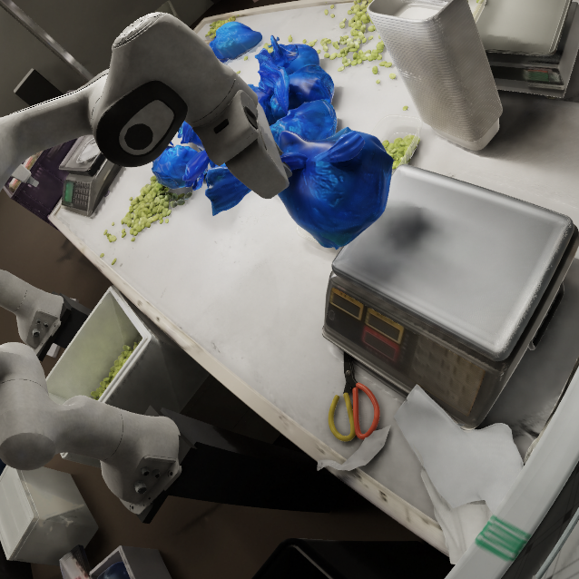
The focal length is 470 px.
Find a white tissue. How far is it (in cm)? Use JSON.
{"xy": [377, 436], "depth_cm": 67.4}
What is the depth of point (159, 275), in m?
1.219
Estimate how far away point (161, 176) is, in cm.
127.6
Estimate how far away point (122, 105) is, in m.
0.472
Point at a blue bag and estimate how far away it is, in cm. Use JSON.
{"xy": [323, 170], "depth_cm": 63.7}
